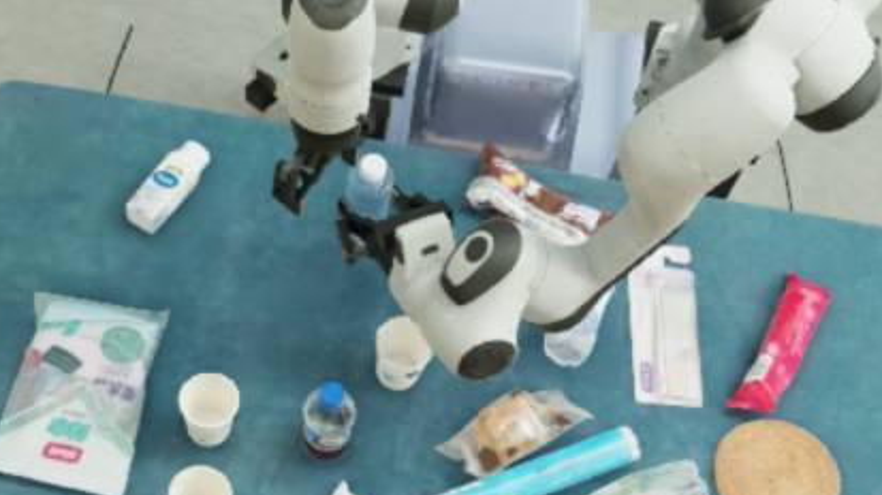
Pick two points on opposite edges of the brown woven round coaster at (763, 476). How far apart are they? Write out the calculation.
True span ≈ 15.9 cm
Opposite edges: (713, 478), (839, 478)
Span in pixels = 839 − 713 = 126 px
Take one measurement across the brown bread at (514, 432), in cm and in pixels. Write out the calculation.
True span ≈ 7.6 cm
Opposite edges: (496, 401), (527, 454)
Span in pixels = √((527 − 496)² + (454 − 401)²) = 61 px
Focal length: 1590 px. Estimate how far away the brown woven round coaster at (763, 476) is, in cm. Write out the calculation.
Distance = focal length × true span ÷ span in pixels = 1590 × 15.9 ÷ 126 = 200.6 cm
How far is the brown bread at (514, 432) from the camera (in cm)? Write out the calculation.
Distance = focal length × true span ÷ span in pixels = 1590 × 7.6 ÷ 61 = 198.1 cm
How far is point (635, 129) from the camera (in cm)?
167.0
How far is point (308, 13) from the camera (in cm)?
153.7
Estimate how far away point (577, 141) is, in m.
2.668
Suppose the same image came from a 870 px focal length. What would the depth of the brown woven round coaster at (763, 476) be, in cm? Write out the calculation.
Distance = focal length × true span ÷ span in pixels = 870 × 15.9 ÷ 126 = 109.8 cm
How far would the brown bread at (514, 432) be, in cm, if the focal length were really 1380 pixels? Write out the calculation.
Distance = focal length × true span ÷ span in pixels = 1380 × 7.6 ÷ 61 = 171.9 cm
